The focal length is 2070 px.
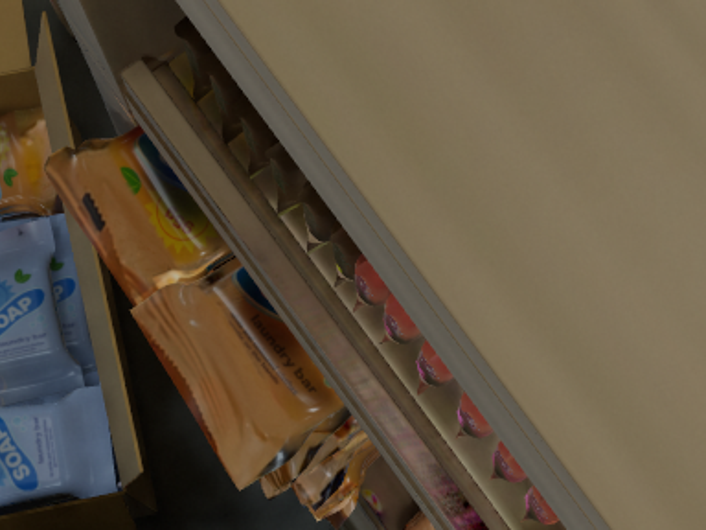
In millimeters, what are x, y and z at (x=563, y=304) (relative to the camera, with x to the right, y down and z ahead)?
(42, 8, 409)

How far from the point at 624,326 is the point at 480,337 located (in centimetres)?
2.8

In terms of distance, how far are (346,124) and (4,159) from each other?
1.289 metres

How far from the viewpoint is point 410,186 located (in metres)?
0.413

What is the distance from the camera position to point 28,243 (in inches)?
62.09

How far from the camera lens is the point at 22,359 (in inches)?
61.11

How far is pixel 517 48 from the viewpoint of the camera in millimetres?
418

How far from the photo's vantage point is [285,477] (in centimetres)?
92.5

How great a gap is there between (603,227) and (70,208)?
534 millimetres

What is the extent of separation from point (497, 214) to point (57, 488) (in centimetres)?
114.7

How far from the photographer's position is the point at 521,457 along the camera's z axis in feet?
1.486

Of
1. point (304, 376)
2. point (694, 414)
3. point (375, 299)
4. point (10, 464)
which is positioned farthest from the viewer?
point (10, 464)

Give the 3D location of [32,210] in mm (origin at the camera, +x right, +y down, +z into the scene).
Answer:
(-261, -44, 1683)

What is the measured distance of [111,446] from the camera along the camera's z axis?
5.041 ft

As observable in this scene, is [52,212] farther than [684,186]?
Yes

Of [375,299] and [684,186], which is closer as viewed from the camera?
[684,186]

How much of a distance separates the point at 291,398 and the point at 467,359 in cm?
45.7

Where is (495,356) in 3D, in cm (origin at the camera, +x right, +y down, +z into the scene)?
(2.8, 1.8, 40.7)

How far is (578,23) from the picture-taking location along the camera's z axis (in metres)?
0.419

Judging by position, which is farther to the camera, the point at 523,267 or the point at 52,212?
the point at 52,212

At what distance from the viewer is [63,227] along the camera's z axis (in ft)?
5.272

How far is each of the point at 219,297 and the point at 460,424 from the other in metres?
0.139

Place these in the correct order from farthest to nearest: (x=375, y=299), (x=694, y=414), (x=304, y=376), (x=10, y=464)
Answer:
(x=10, y=464) → (x=304, y=376) → (x=375, y=299) → (x=694, y=414)
